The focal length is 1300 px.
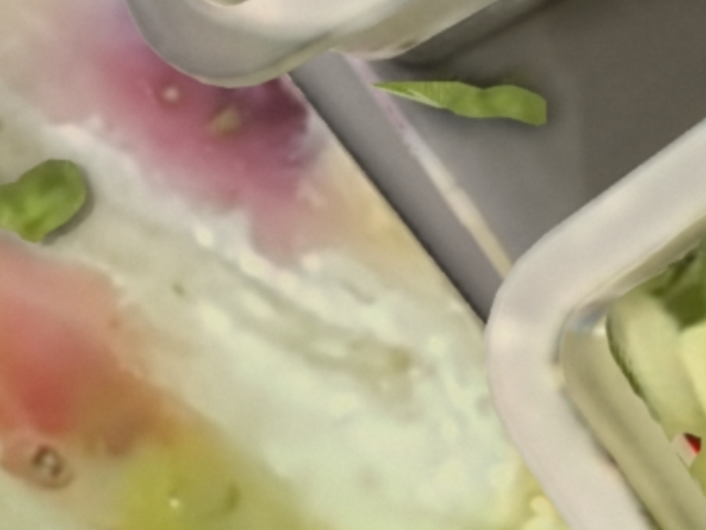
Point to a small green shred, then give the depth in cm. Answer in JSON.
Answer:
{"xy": [496, 98], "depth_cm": 32.9}

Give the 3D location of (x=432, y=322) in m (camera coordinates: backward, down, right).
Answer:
(-0.328, 0.014, 0.020)

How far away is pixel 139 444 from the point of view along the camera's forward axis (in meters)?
0.340

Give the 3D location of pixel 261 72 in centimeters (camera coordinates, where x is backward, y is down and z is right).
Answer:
(-22.7, -3.3, -1.5)

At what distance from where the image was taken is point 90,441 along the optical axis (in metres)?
0.342

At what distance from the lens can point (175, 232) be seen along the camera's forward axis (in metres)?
0.341

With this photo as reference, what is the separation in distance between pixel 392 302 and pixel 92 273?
78 millimetres

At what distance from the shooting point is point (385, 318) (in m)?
0.330

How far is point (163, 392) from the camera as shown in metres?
0.339

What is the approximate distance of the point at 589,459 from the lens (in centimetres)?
21.0

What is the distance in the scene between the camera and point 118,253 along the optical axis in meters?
0.344

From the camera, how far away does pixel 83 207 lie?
0.346m
